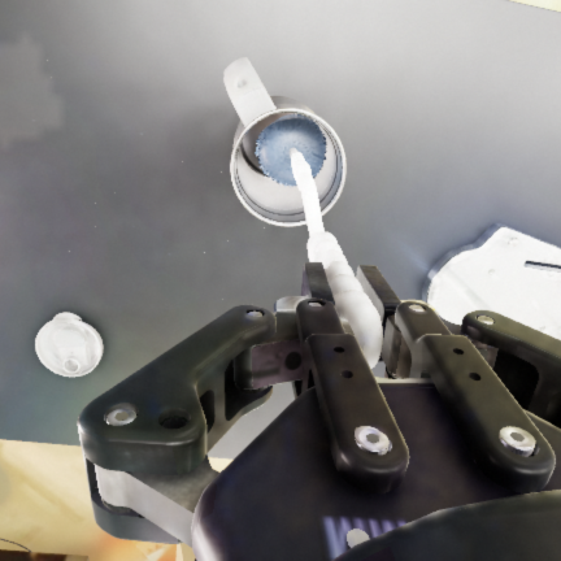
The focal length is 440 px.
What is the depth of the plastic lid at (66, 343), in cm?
59.3
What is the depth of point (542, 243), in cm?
57.5
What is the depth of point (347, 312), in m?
0.135
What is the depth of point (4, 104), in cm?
49.5
